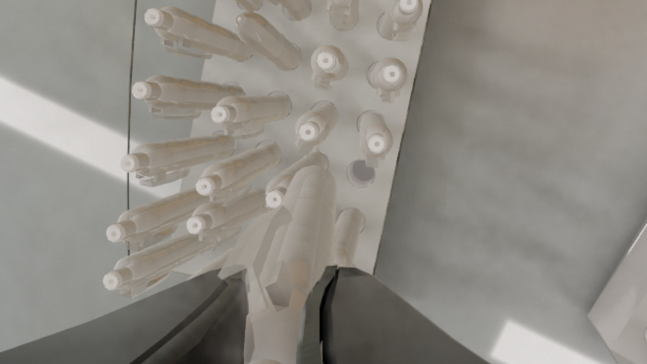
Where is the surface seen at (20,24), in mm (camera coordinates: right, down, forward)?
(-125, -65, 361)

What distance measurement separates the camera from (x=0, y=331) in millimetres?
368

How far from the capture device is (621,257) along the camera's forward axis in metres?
0.35

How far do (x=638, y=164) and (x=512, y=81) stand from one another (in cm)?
6.0

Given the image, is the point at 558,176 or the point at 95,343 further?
the point at 558,176

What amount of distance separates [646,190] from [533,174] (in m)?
0.04

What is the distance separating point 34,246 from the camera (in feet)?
1.20

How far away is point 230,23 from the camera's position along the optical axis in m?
0.31

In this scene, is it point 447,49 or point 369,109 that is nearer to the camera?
point 369,109

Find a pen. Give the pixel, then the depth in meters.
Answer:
(176, 95), 0.234 meters

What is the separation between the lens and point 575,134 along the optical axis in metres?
0.35

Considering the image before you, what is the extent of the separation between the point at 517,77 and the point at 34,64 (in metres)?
0.20

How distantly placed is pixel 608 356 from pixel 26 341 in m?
0.24

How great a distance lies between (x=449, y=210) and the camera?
0.35 meters

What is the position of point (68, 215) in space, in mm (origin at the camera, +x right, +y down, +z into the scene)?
(-106, 14, 363)

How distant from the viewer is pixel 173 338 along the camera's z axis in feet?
0.15

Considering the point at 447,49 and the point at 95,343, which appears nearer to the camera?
the point at 95,343

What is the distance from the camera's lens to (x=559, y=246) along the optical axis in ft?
1.15
